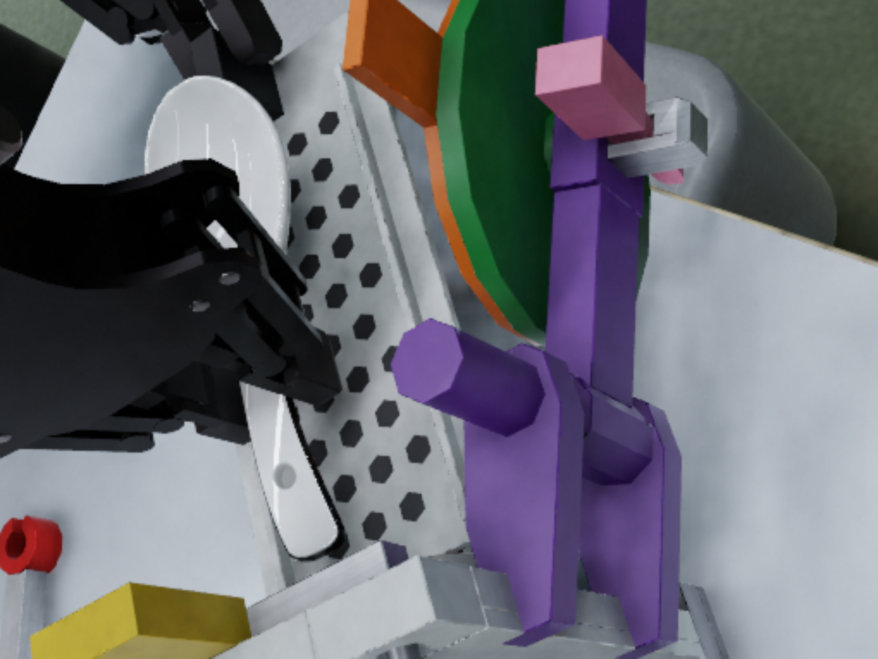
[INFO] the purple-handled pin depth (mm): 246
[INFO] Euclidean distance the purple-handled pin at (491, 400) to the pink block at (586, 78) (mm): 71
[INFO] viewer distance to the pink block (mm): 269
[INFO] the purple-handled pin measured width (mm): 15
